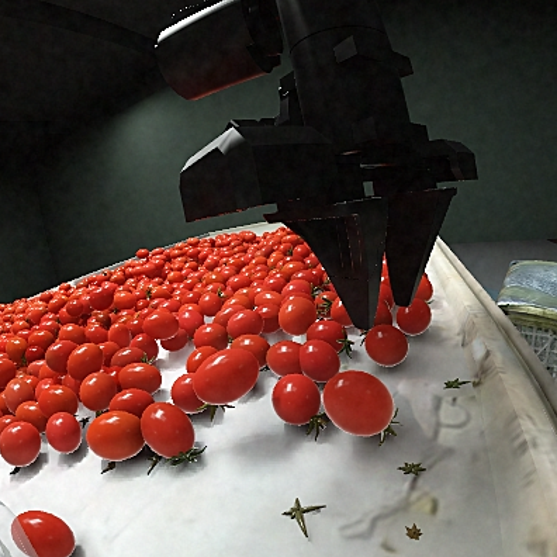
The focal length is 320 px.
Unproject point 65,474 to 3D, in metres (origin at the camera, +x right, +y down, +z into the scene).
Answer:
(-0.116, 0.104, 0.122)

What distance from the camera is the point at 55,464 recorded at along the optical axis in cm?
13.0

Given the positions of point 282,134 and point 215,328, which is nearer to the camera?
point 282,134

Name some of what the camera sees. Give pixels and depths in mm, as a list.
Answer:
- cherry tomato (387, 350): 172 mm

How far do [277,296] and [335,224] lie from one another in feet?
0.443

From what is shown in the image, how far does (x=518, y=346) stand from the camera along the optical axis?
6.62 inches

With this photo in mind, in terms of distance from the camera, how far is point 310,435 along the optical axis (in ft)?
0.455

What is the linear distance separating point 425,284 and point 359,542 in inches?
8.54

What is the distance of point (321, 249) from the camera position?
0.518 feet

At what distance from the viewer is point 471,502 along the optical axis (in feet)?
0.256

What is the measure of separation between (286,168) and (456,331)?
0.180m

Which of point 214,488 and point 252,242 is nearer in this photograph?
point 214,488

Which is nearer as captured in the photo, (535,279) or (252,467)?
(252,467)

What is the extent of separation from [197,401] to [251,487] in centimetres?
6.2

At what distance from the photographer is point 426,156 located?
0.593 ft

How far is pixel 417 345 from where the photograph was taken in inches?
7.85

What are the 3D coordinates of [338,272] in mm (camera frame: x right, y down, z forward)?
(30, -3, 157)

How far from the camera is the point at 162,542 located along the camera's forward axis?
86mm
